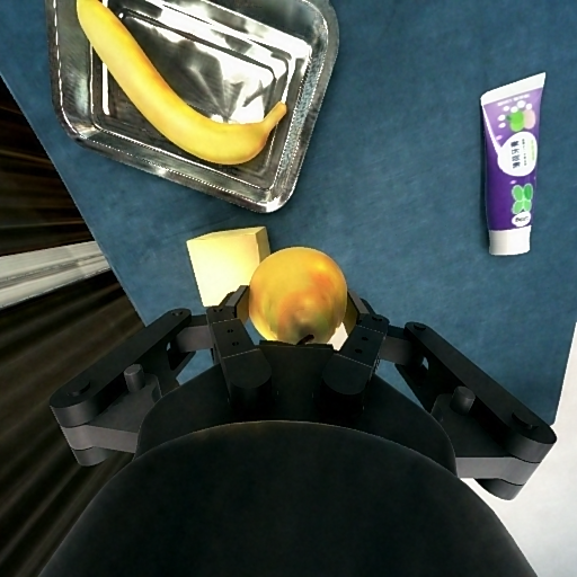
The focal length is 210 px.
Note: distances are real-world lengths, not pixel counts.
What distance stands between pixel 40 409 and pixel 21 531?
11.6 centimetres

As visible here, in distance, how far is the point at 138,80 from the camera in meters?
0.189

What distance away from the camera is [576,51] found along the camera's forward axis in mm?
197

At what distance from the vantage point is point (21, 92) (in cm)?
22.6

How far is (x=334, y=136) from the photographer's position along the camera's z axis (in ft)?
0.749

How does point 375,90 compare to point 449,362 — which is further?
point 375,90

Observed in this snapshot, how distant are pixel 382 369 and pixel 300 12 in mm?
418

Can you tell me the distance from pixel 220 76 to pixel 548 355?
55.2 centimetres

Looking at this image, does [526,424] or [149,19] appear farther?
[149,19]

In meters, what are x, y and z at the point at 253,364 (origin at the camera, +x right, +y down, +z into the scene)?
(-0.011, 0.023, 0.064)

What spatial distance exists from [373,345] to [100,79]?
35.1 centimetres

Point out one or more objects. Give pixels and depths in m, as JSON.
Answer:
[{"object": "toothpaste tube", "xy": [516, 183], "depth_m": 0.213}, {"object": "yellow pear", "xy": [312, 308], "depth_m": 0.102}, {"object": "yellow banana", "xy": [180, 120], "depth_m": 0.199}]

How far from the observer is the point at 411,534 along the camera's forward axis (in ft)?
0.065

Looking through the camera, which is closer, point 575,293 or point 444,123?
point 444,123

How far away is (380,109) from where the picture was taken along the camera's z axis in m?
0.218

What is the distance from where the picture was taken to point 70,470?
0.274m

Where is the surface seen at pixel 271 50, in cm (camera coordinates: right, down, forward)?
(-1.7, -22.8, 20.5)

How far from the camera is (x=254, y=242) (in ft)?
0.667
